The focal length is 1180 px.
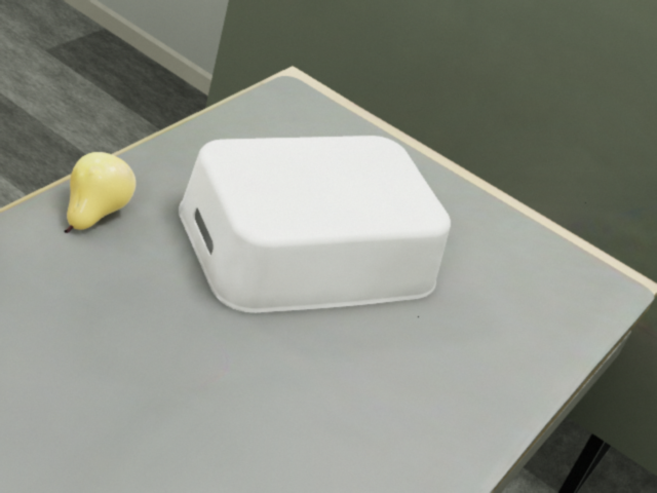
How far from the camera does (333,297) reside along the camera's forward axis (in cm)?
129.3

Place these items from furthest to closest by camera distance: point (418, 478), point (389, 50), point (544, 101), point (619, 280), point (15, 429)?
1. point (389, 50)
2. point (544, 101)
3. point (619, 280)
4. point (418, 478)
5. point (15, 429)

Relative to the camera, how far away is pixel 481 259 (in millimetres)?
1438

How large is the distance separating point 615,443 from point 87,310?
1157mm

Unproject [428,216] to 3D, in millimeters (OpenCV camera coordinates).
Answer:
(112, -34, 1316)

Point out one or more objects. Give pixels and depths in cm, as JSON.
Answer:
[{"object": "white box", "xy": [334, 252], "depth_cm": 125.6}, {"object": "yellow fruit", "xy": [93, 176], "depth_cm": 127.8}]

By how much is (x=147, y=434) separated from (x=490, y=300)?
46.9cm

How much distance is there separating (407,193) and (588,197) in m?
0.629

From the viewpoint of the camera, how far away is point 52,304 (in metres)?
1.200

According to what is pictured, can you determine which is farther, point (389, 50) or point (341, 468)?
point (389, 50)

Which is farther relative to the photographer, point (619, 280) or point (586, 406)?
point (586, 406)

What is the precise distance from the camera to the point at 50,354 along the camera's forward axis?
3.763 ft

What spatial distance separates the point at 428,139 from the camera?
2.008 metres

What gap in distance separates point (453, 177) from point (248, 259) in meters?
0.431

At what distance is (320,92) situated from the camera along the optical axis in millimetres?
1641

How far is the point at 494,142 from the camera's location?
6.348ft

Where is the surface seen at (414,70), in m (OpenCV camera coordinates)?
(0.143, -0.294, 1.967)

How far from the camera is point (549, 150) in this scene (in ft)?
6.174
